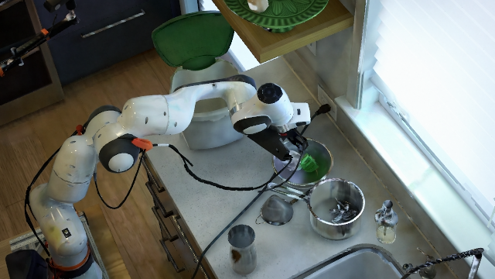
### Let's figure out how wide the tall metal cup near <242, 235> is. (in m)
0.08

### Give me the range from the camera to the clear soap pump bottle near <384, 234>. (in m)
2.49

